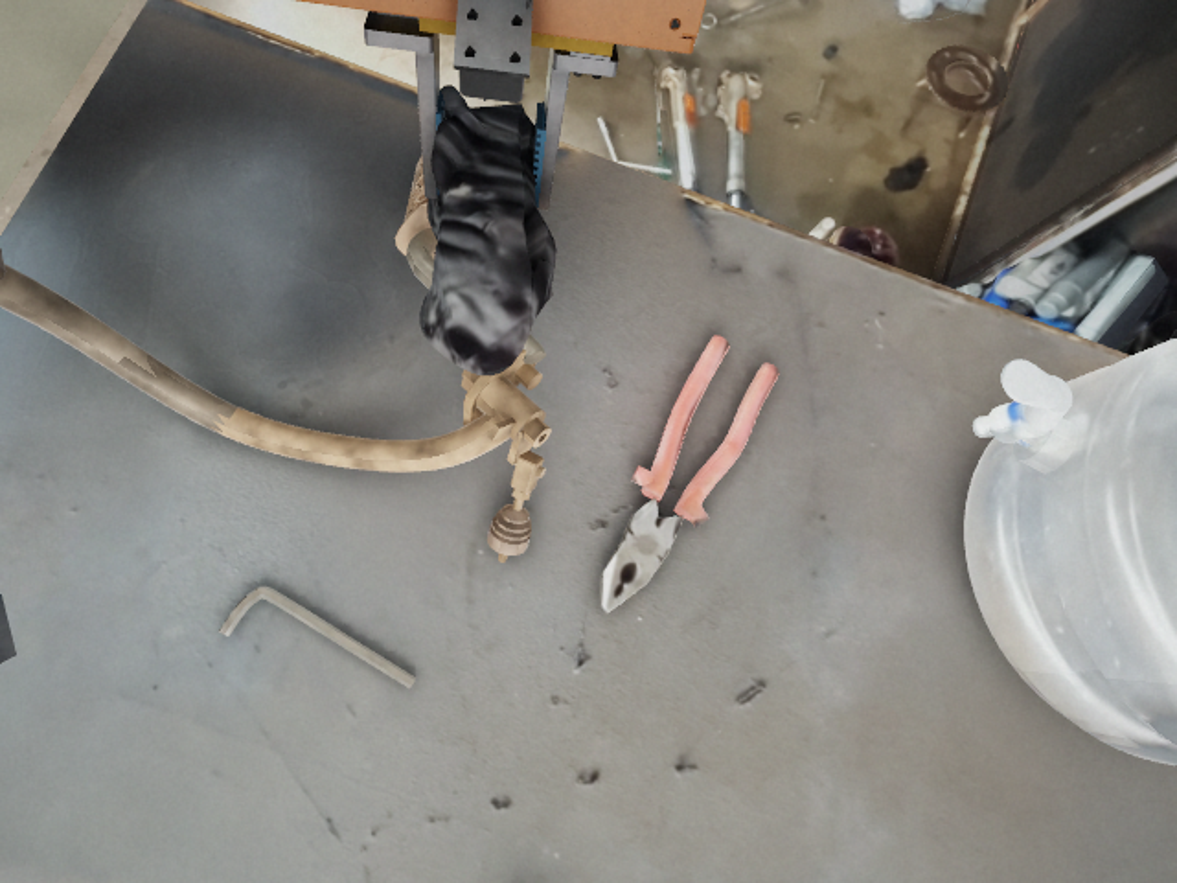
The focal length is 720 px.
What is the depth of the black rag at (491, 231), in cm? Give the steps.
Physical size ≈ 12.8 cm
Endpoints: (481, 375), (500, 104)
Size in pixels = sqrt((500 - 481)^2 + (375 - 104)^2) = 272 px
Distance = focal length * physical size / size in pixels = 720 * 12.8 / 272 = 33.9 cm
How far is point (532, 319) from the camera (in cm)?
31.6
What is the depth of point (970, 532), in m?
0.50
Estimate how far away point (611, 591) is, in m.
0.47
